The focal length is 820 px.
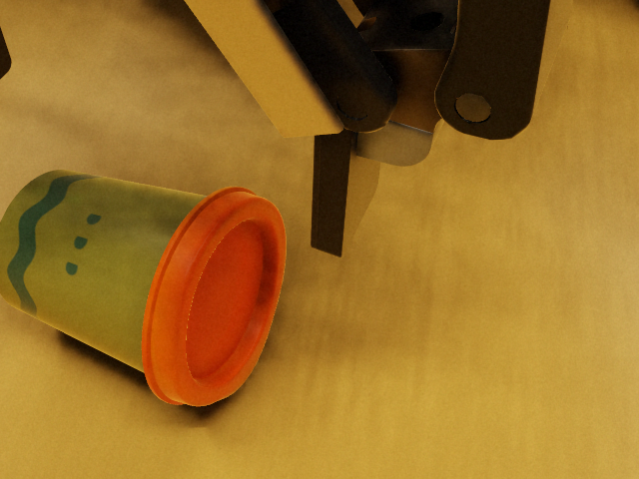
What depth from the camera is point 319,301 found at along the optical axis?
0.740 feet

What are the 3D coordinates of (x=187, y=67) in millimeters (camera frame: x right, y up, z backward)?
(-46, 60, -285)

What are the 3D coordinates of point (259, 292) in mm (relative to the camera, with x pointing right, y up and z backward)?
(-15, -14, -208)

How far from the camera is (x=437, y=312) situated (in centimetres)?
22.4

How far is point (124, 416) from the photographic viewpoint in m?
0.20

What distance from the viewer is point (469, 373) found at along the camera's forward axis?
213 mm

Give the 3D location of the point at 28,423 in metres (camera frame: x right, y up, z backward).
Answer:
(-0.071, -0.045, -0.200)

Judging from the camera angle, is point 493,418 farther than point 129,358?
Yes

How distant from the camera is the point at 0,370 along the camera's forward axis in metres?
0.21

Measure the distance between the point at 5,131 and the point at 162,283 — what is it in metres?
0.12

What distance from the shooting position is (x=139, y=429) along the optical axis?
200 mm

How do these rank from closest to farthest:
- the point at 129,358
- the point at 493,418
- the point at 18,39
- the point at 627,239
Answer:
the point at 129,358, the point at 493,418, the point at 627,239, the point at 18,39

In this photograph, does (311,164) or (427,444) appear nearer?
(427,444)

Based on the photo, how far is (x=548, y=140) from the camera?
0.881ft

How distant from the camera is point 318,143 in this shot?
138 mm

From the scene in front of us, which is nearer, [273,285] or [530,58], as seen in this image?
[530,58]

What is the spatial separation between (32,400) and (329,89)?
0.12m

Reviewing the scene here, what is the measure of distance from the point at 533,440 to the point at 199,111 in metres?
0.15

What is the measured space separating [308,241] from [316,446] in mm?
63

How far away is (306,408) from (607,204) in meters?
0.12

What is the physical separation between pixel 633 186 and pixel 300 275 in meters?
0.11

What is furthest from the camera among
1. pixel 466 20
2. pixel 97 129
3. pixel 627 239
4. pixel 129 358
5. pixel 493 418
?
pixel 97 129

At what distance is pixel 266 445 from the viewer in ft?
0.65
